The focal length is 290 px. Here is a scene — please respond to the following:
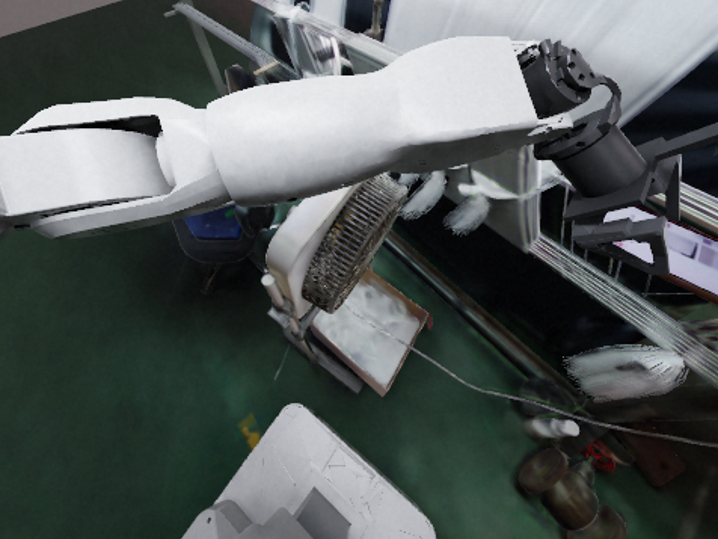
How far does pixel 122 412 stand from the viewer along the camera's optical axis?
3.628 ft

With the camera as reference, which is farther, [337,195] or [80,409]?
[80,409]

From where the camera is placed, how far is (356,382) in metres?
1.150

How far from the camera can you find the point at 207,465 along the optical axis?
1.048 meters

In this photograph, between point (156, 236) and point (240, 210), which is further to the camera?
point (156, 236)

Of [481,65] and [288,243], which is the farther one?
[288,243]

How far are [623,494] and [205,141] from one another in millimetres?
1488

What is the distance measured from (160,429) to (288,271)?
106.4cm

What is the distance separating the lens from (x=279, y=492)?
0.829 metres

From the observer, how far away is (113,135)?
0.662 feet

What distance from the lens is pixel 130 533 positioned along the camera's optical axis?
3.170 ft

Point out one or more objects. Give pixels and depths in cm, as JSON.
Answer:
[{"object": "office chair", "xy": [264, 218], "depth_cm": 106.1}]

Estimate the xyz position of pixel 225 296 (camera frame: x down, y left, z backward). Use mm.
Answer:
(109, 628, -1319)

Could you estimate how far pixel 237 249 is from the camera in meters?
0.980

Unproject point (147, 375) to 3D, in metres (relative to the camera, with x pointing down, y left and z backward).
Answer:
(0.412, 0.866, -1.165)

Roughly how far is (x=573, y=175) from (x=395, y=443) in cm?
104.9

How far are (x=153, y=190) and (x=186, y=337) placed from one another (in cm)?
121.0

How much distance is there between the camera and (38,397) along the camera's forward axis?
3.663 feet
